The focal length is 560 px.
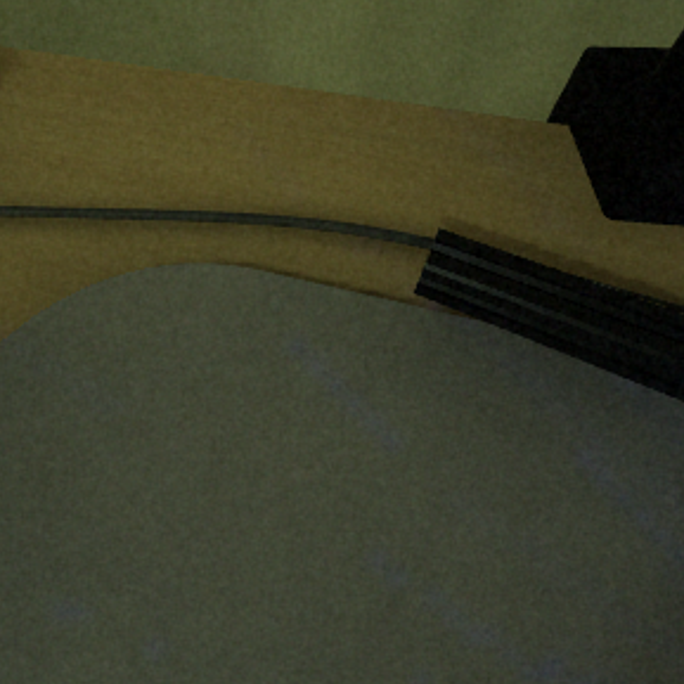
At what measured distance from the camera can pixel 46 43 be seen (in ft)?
2.77

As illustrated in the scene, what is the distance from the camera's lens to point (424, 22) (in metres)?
0.98

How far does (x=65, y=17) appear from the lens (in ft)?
2.65

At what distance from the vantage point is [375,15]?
940mm

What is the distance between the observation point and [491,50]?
41.93 inches

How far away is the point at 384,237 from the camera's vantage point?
245mm
